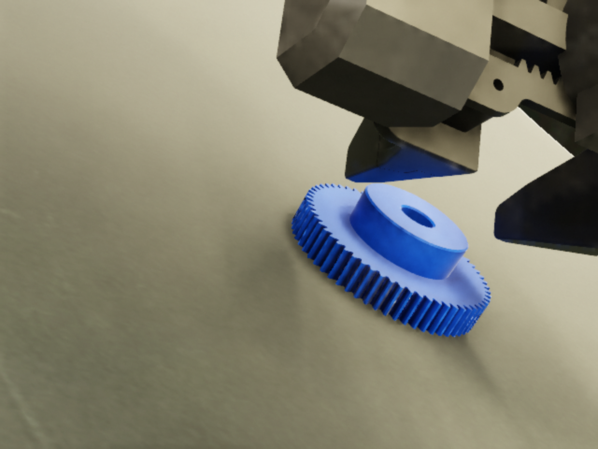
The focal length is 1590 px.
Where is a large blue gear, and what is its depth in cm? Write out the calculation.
Location: (385, 268)
Opposite edges: (304, 198), (486, 307)
Size in the image = √((486 - 304)² + (307 - 198)²) = 212 px
Physical size ≈ 6.2 cm
Distance = focal length · physical size / size in the image = 1590 · 6.2 / 212 = 46.5 cm
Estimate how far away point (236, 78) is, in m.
0.57
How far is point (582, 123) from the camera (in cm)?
37.0
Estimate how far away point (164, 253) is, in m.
0.41
